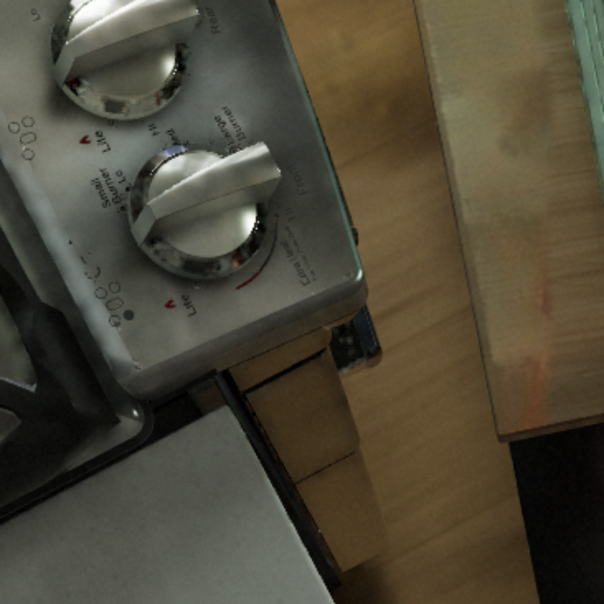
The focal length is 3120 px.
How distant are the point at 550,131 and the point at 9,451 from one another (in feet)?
1.133

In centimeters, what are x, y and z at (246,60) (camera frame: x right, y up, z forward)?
(-2.1, 9.2, 119.0)

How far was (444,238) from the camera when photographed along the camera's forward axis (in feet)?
6.851

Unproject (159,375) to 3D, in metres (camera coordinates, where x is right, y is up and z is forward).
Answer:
(-0.052, -0.027, 1.139)

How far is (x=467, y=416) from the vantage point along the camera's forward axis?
206.6cm

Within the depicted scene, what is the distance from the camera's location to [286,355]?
1.233 metres

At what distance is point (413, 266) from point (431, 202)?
0.046 metres

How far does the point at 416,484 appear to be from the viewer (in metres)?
2.060

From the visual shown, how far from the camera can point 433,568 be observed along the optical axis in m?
2.049

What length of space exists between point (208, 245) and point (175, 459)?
8.2cm

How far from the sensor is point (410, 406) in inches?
81.47

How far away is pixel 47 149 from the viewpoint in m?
1.156

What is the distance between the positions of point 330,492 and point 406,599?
40.9 cm

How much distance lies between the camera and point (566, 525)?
1924 mm
